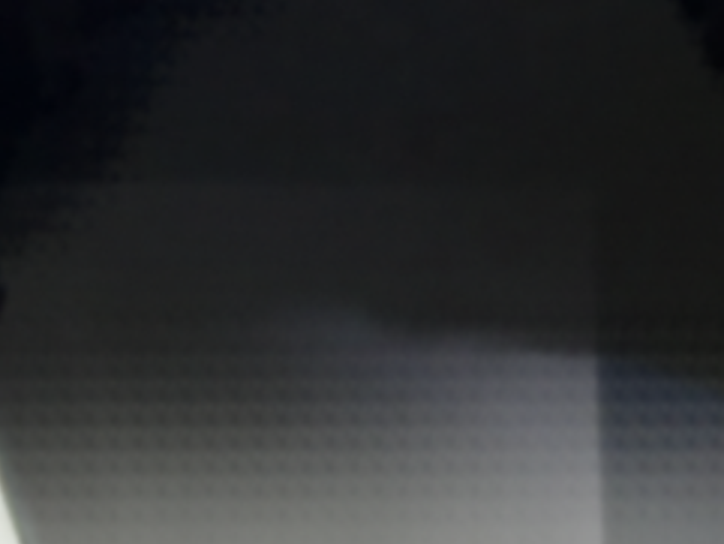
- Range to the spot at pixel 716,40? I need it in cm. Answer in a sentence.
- In this image, the depth of the spot at pixel 716,40 is roughly 10.8 cm.
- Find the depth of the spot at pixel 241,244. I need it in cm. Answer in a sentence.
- From where the picture was taken, the spot at pixel 241,244 is about 12.1 cm away.
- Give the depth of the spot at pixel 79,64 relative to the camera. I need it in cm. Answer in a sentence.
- In this image, the depth of the spot at pixel 79,64 is roughly 10.9 cm.
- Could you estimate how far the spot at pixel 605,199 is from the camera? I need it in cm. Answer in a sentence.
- The camera sees the spot at pixel 605,199 at a depth of 11.8 cm.
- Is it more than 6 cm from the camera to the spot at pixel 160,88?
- yes
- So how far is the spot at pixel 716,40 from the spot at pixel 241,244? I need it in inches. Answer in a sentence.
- Measured in 3D, the distance from the spot at pixel 716,40 to the spot at pixel 241,244 is 1.4 in.
